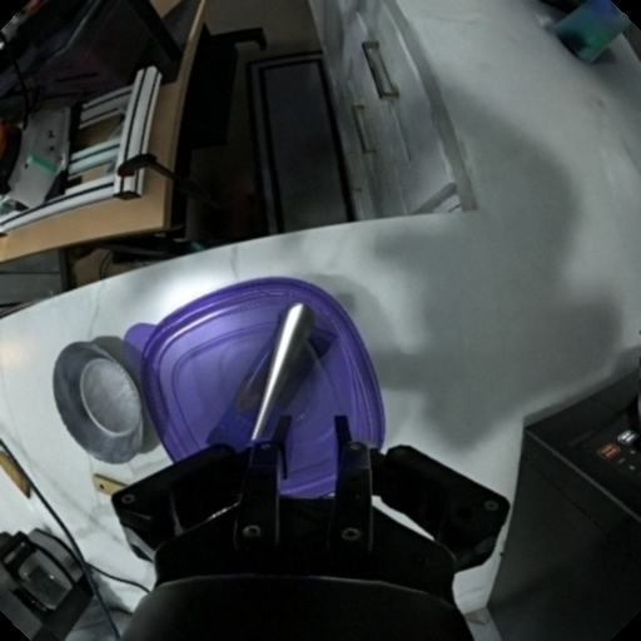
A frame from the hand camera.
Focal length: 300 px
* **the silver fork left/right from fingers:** 1.6 cm left
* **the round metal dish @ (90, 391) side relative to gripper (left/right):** left
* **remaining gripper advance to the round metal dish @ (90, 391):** 9.0 cm
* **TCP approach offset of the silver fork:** 2.8 cm
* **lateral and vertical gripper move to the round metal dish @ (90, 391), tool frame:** 25.1 cm left, then 2.3 cm down
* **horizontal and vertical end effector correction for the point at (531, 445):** 20.3 cm right, then 5.8 cm down
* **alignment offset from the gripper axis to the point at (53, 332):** 31.1 cm left, then 4.1 cm up
